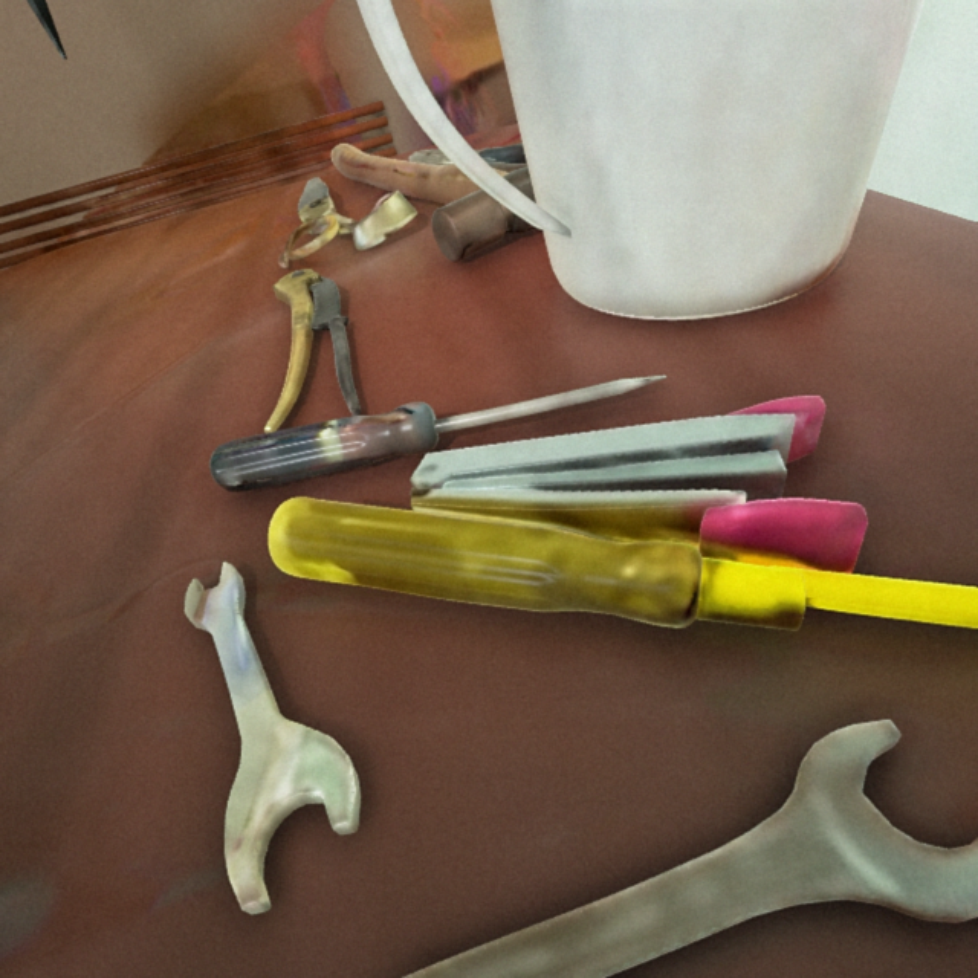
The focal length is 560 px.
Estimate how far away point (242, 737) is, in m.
0.110
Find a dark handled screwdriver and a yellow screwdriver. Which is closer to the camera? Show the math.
Dark handled screwdriver: pixel (257, 456), depth ≈ 16.7 cm
Yellow screwdriver: pixel (497, 550), depth ≈ 11.5 cm
Comparison: 11.5 < 16.7
Closer: yellow screwdriver
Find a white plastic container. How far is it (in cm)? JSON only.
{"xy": [764, 171], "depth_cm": 16.2}
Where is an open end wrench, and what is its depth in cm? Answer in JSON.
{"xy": [836, 864], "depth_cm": 7.7}
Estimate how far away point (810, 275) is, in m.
0.192
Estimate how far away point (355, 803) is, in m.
0.097
